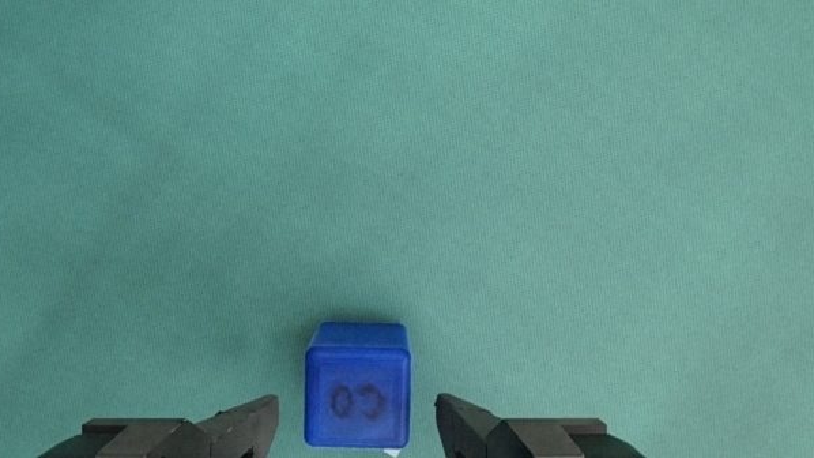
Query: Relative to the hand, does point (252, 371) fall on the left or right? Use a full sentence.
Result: In the photo, point (252, 371) is found to the left of the gripper.
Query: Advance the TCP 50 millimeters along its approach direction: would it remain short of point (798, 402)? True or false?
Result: false
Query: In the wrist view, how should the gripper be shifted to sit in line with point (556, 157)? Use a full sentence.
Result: In the wrist camera view, aligning the jaws with point (556, 157) takes a move of 87 millimeters right and 98 millimeters up.
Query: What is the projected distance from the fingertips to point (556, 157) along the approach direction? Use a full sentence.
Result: Measured along the approach axis, the fingertips are short of point (556, 157) by 36 millimeters.
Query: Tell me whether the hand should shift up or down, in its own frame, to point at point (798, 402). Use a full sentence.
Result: To aim directly at point (798, 402), the end effector must shift, in its own frame, down.
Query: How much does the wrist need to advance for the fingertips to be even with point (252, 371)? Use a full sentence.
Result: The approach-axis offset between the TCP and point (252, 371) is 38 millimeters.
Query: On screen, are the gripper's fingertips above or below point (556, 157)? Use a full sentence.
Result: The gripper's fingertips appear below point (556, 157) in the photo.
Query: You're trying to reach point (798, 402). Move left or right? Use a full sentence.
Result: Relative to the end effector, point (798, 402) falls on the right.
